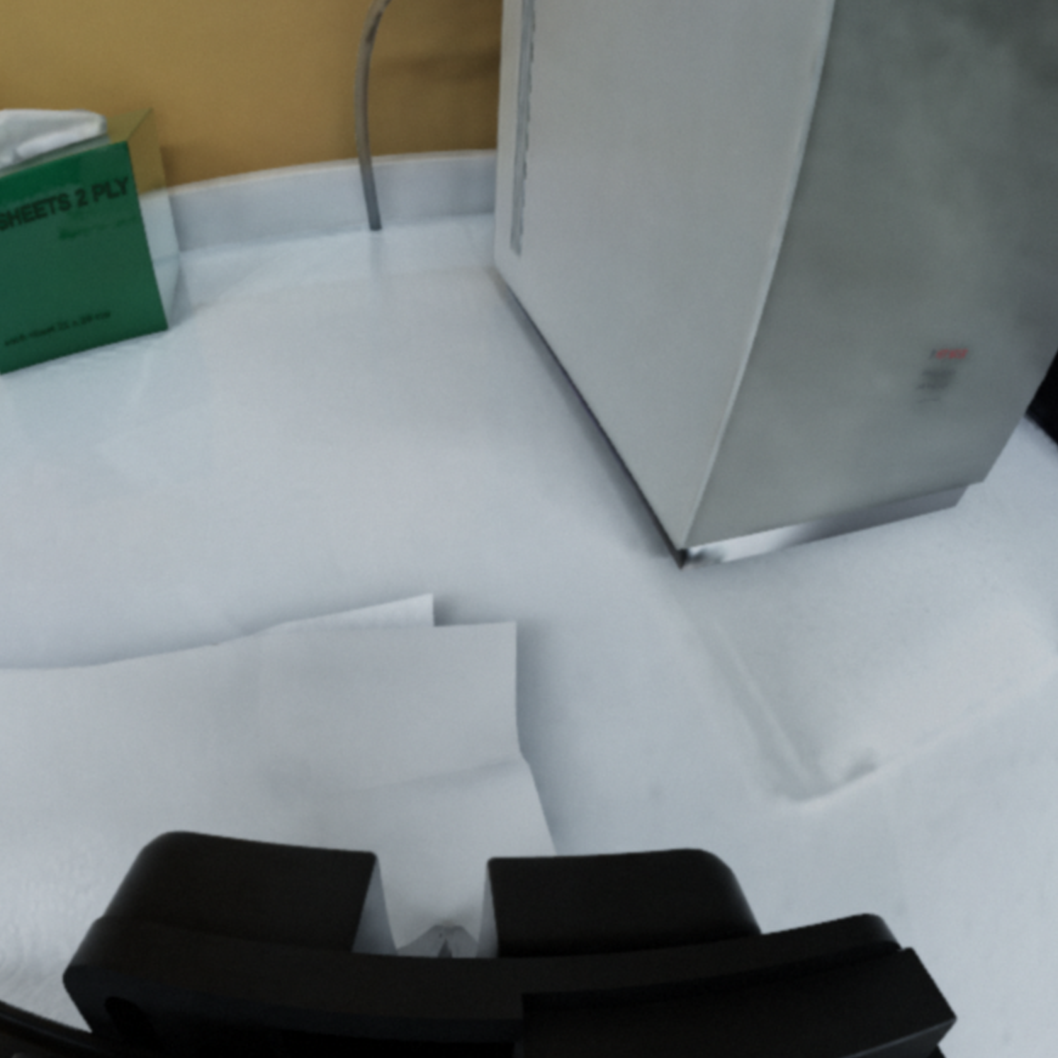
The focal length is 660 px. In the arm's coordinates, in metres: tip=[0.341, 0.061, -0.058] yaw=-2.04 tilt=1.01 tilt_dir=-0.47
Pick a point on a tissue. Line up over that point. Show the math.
Tissue: at (2, 143)
Spot straight below the gripper: (448, 941)
Gap right in the image ≈ -0.253 m
Gap up in the image ≈ 0.299 m
Image right, in the arm's axes = (cos(yaw), sin(yaw)) = (cos(-2.04), sin(-2.04)) = (-0.452, -0.892)
Image up, in the arm's axes = (-sin(yaw), cos(yaw)) = (0.892, -0.452)
Move = gap right × image right + gap up × image up = -0.253 × (-0.452, -0.892) + 0.299 × (0.892, -0.452) = (0.381, 0.091) m
Goal = tip + move = (0.341, 0.061) + (0.381, 0.091) = (0.722, 0.152) m
Distance to move = √(0.381² + 0.091²) = 0.392 m
Lined up before moving (within 0.02 m)? 0.392 ≥ 0.02, so no
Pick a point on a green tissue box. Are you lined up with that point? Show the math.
Green tissue box: at (65, 270)
Spot straight below the gripper: (448, 941)
Gap right in the image ≈ -0.221 m
Gap up in the image ≈ 0.281 m
Image right, in the arm's axes = (cos(yaw), sin(yaw)) = (cos(-2.04), sin(-2.04)) = (-0.452, -0.892)
Image up, in the arm's axes = (-sin(yaw), cos(yaw)) = (0.892, -0.452)
Move = gap right × image right + gap up × image up = -0.221 × (-0.452, -0.892) + 0.281 × (0.892, -0.452) = (0.351, 0.070) m
Goal = tip + move = (0.341, 0.061) + (0.351, 0.070) = (0.692, 0.131) m
Distance to move = √(0.351² + 0.070²) = 0.358 m
Lined up (within 0.02 m)? 0.358 ≥ 0.02, so no
